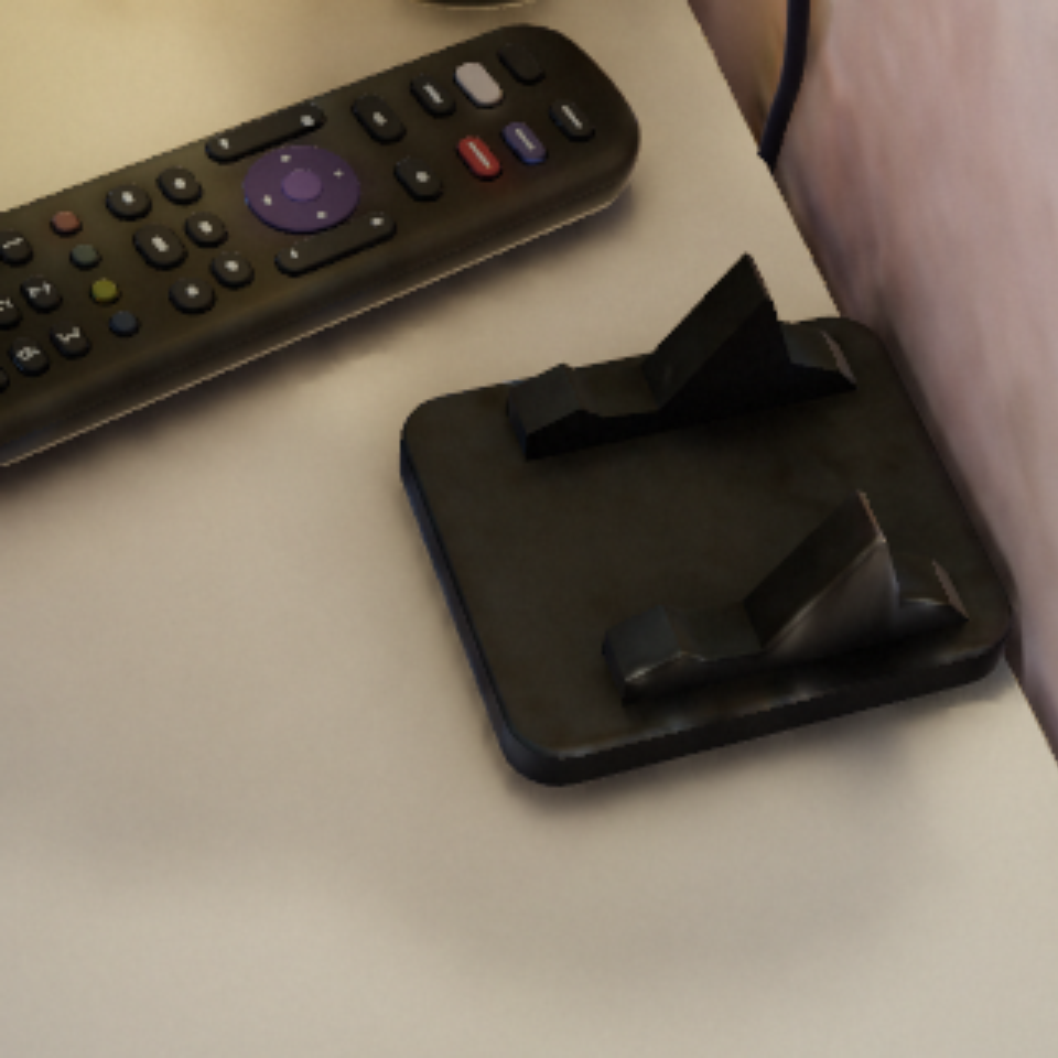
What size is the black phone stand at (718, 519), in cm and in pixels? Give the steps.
True size ~ 11.1 cm
Edge pixels: (453, 619), (931, 440)
Size in the image = sqrt((931 - 453)**2 + (619 - 440)**2) = 510 px
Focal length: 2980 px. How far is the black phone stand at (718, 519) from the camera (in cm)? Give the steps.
Depth = focal length * true size / size in the image = 2980 * 11.1 / 510 = 64.9 cm
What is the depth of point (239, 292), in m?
0.619
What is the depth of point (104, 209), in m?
0.627
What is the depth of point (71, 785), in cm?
57.1
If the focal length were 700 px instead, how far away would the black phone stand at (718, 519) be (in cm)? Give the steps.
Depth = focal length * true size / size in the image = 700 * 11.1 / 510 = 15.2 cm
